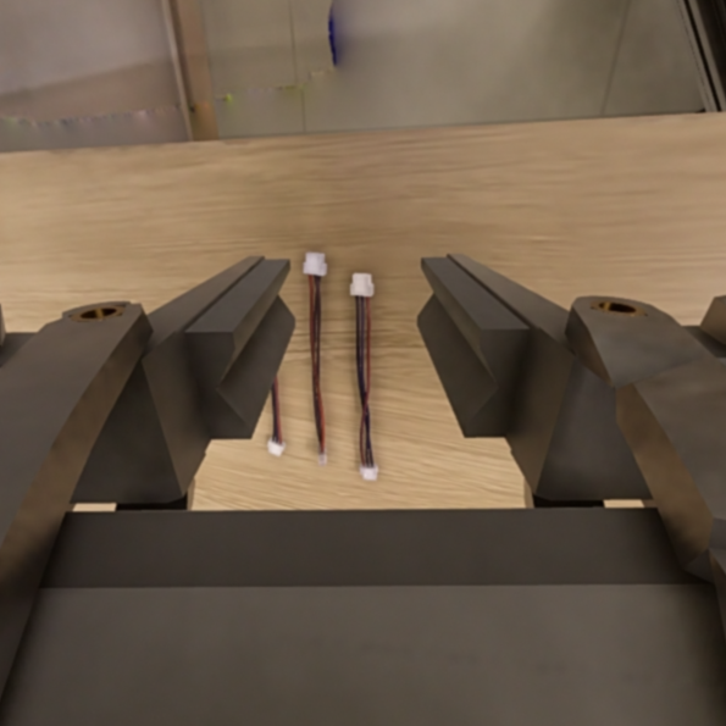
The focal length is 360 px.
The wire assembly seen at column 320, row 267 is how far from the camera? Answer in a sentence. Relative to the camera, the wire assembly seen at column 320, row 267 sits at a depth of 0.166 m.
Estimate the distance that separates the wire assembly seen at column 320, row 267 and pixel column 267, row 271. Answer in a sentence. The 3D distance between the wire assembly seen at column 320, row 267 and pixel column 267, row 271 comes to 0.078 m.
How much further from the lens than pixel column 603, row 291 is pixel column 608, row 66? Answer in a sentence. From the camera, pixel column 608, row 66 is more distant than pixel column 603, row 291 by 0.502 m.
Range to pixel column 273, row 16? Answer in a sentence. The camera is separated from pixel column 273, row 16 by 0.725 m.
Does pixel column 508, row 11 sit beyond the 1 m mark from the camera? no
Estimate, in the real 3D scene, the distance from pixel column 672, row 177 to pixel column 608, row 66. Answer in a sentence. The Euclidean distance from pixel column 672, row 177 to pixel column 608, row 66 measures 0.778 m.
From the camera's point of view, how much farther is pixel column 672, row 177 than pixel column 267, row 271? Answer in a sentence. The front-to-back separation from pixel column 267, row 271 back to pixel column 672, row 177 is 0.036 m.
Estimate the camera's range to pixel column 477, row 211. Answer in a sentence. The camera sees pixel column 477, row 211 at a depth of 0.145 m.
